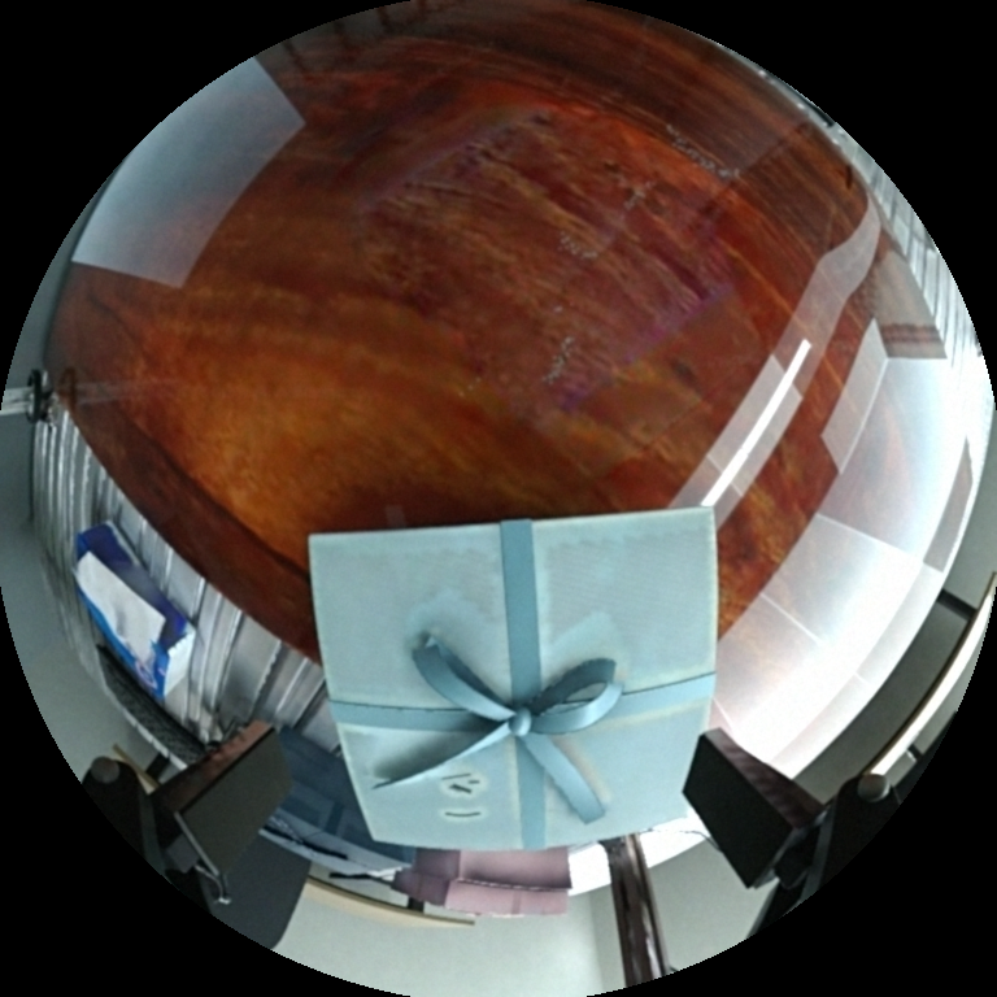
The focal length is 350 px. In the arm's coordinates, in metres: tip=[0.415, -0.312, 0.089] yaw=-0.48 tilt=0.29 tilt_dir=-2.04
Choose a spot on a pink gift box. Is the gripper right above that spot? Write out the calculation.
Pink gift box: pixel (421, 884)
Going straight down, the gripper lands at: (488, 663)
Error right in the picture ≈ -0.076 m
Error up in the picture ≈ -0.353 m
Picture right, in the arm's axes = (cos(yaw), sin(yaw)) = (cos(-0.48), sin(-0.48)) = (0.887, -0.462)
Picture up, in the arm's axes = (-sin(yaw), cos(yaw)) = (0.462, 0.887)
Move = error right · picture right + error up · picture up = -0.076 · (0.887, -0.462) + (-0.353) · (0.462, 0.887) = (-0.230, -0.278) m
New position = tip + move = (0.415, -0.312) + (-0.230, -0.278) = (0.185, -0.590) m
Length of the move = √((-0.230)² + (-0.278)²) = 0.361 m
Lined up (within 0.02 m)? 0.361 ≥ 0.02, so no
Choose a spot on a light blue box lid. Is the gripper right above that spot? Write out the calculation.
Light blue box lid: pixel (613, 632)
Going straight down, the gripper lands at: (488, 663)
Error right in the picture ≈ 0.041 m
Error up in the picture ≈ 0.009 m
Picture right, in the arm's axes = (cos(yaw), sin(yaw)) = (cos(-0.48), sin(-0.48)) = (0.887, -0.462)
Picture up, in the arm's axes = (-sin(yaw), cos(yaw)) = (0.462, 0.887)
Move = error right · picture right + error up · picture up = 0.041 · (0.887, -0.462) + 0.009 · (0.462, 0.887) = (0.041, -0.011) m
New position = tip + move = (0.415, -0.312) + (0.041, -0.011) = (0.456, -0.323) m
Length of the move = √(0.041² + (-0.011)²) = 0.042 m
Lined up (within 0.02 m)? 0.042 ≥ 0.02, so no
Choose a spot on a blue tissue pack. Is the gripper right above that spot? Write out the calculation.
Blue tissue pack: pixel (165, 643)
Going straight down, the gripper lands at: (488, 663)
Error right in the picture ≈ -0.247 m
Error up in the picture ≈ -0.065 m, after correcting for the viewing angle (in raw pixels, the point is above the landing spot)
Picture right, in the arm's axes = (cos(yaw), sin(yaw)) = (cos(-0.48), sin(-0.48)) = (0.887, -0.462)
Picture up, in the arm's axes = (-sin(yaw), cos(yaw)) = (0.462, 0.887)
Move = error right · picture right + error up · picture up = -0.247 · (0.887, -0.462) + (-0.065) · (0.462, 0.887) = (-0.249, 0.056) m
New position = tip + move = (0.415, -0.312) + (-0.249, 0.056) = (0.166, -0.256) m
Length of the move = √((-0.249)² + 0.056²) = 0.255 m
Lined up (within 0.02 m)? 0.255 ≥ 0.02, so no
